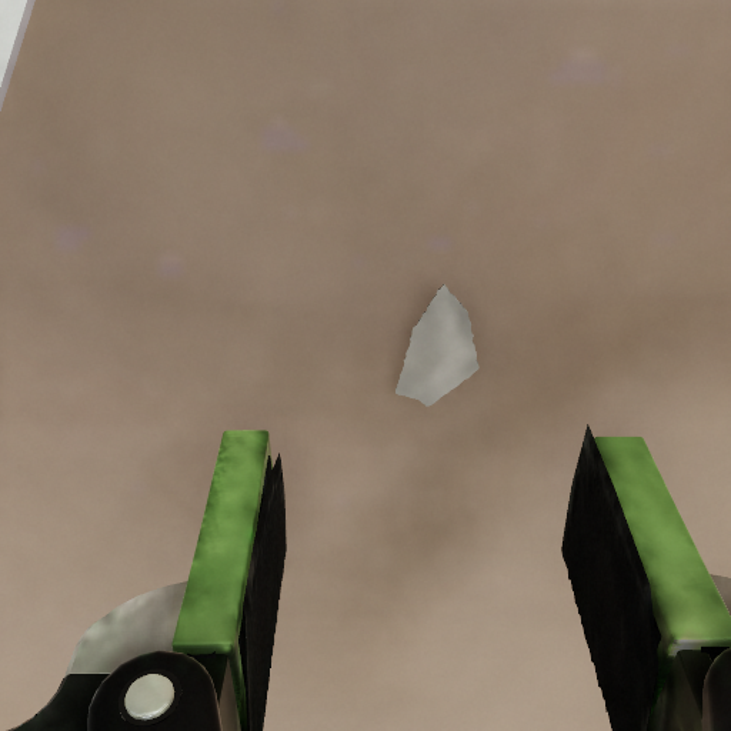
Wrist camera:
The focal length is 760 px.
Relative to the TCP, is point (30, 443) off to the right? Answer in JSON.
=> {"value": false}
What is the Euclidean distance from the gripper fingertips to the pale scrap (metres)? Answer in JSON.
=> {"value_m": 0.024}
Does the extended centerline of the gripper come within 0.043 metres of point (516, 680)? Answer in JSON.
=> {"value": false}
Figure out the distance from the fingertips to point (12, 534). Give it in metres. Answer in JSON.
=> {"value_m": 0.096}
